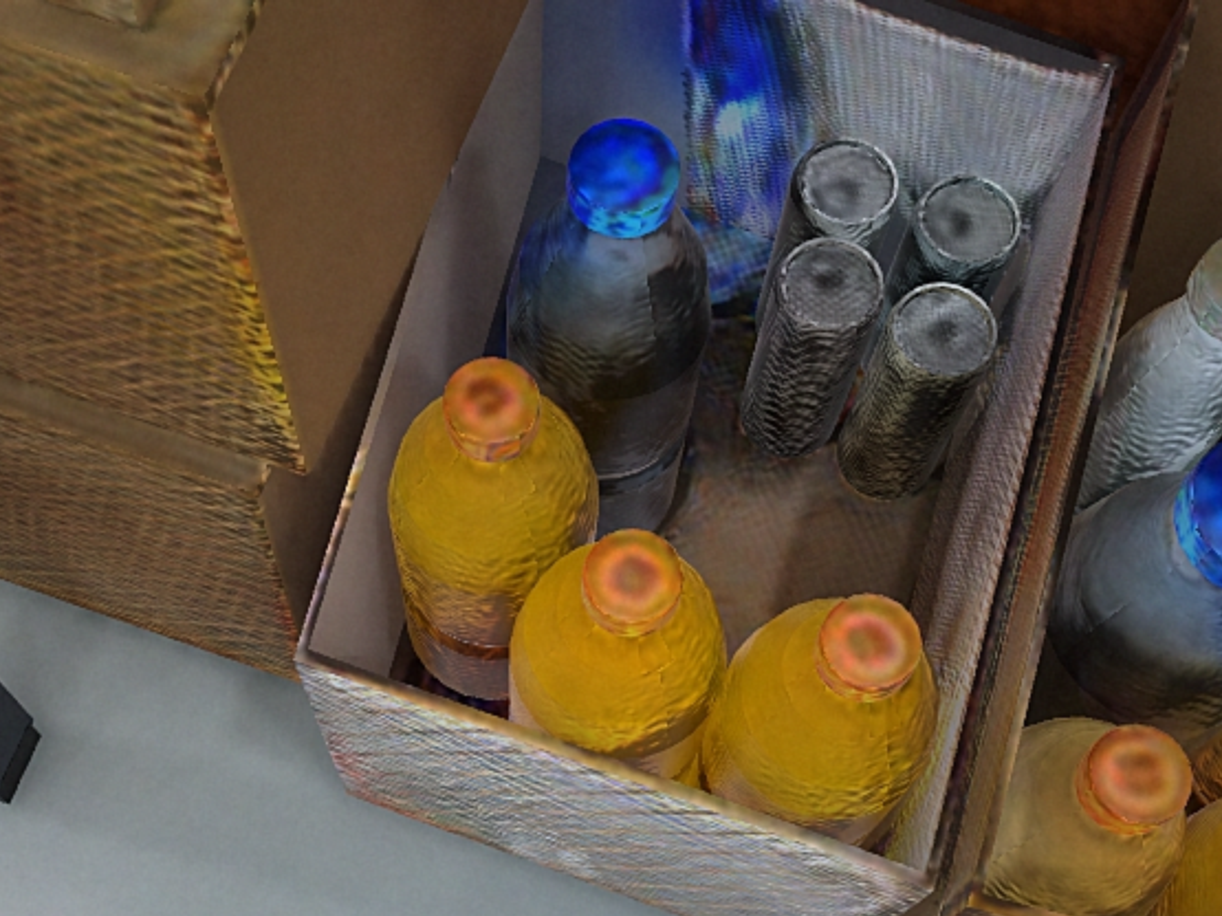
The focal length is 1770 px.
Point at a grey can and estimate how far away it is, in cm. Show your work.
Location: (919, 415)
Endpoints: (867, 367), (961, 414)
Span in pixels = √((961 − 867)² + (414 − 367)²) = 105 px
Physical span ≈ 5.0 cm
Distance = focal length × physical span / span in pixels = 1770 × 5.0 / 105 = 84.3 cm
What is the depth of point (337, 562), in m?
0.693
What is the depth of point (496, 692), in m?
0.868
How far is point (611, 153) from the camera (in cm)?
65.5
